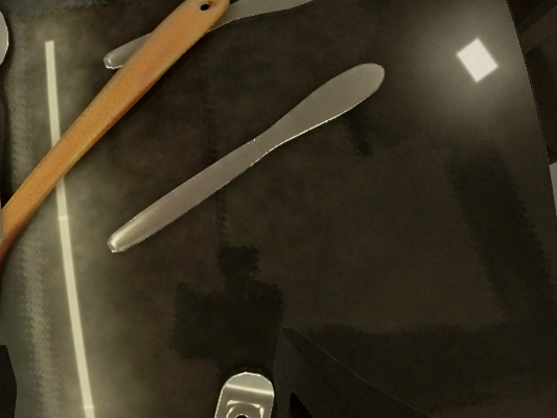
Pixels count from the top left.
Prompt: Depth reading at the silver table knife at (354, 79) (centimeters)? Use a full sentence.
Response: The camera is separated from the silver table knife at (354, 79) by 29.0 cm.

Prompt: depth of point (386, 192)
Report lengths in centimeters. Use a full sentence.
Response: From the lens, point (386, 192) is about 28.7 cm away.

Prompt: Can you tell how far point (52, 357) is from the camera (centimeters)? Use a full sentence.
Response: The camera sees point (52, 357) at a depth of 26.2 cm.

